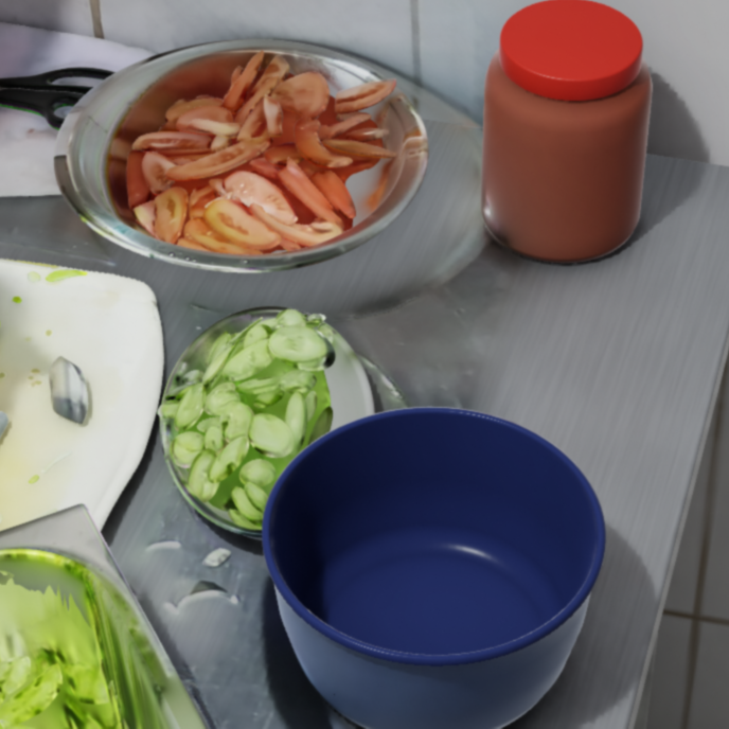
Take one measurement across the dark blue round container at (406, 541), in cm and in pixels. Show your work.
Physical size ≈ 18.8 cm
Edge pixels: (267, 567), (600, 567)
Apparent size = 600 − 267 = 333 px
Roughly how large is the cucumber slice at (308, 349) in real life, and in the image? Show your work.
Physical size ≈ 4.3 cm
Edge pixels: (270, 335), (334, 359)
Apparent size = √((334 − 270)² + (359 − 335)²) = 68 px
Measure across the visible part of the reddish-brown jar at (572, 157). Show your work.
Physical size ≈ 11.3 cm
Edge pixels: (482, 153), (645, 161)
Apparent size = √((645 − 482)² + (161 − 153)²) = 163 px
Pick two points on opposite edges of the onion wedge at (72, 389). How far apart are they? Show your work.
Physical size ≈ 2.3 cm
Edge pixels: (51, 392), (86, 388)
Apparent size = √((86 − 51)² + (392 − 388)²) = 35 px
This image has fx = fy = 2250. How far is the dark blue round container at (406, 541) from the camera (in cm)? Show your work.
Depth = focal length × physical size ÷ apparent size = 2250 × 18.8 ÷ 333 = 127.0 cm
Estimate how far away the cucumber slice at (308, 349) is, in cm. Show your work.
Depth = focal length × physical size ÷ apparent size = 2250 × 4.3 ÷ 68 = 142.3 cm
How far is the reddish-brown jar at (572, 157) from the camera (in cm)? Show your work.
Depth = focal length × physical size ÷ apparent size = 2250 × 11.3 ÷ 163 = 156.0 cm
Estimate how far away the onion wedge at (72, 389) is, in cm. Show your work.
Depth = focal length × physical size ÷ apparent size = 2250 × 2.3 ÷ 35 = 147.9 cm
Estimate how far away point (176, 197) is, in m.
1.574
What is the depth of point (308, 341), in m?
1.407
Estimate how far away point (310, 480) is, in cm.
131.2
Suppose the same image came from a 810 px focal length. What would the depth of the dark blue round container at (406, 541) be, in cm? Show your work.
Depth = focal length × physical size ÷ apparent size = 810 × 18.8 ÷ 333 = 45.7 cm
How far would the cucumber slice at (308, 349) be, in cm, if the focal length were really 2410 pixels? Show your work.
Depth = focal length × physical size ÷ apparent size = 2410 × 4.3 ÷ 68 = 152.4 cm
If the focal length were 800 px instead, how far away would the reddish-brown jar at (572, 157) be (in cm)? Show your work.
Depth = focal length × physical size ÷ apparent size = 800 × 11.3 ÷ 163 = 55.5 cm
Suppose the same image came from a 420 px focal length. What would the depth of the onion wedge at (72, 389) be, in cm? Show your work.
Depth = focal length × physical size ÷ apparent size = 420 × 2.3 ÷ 35 = 27.6 cm
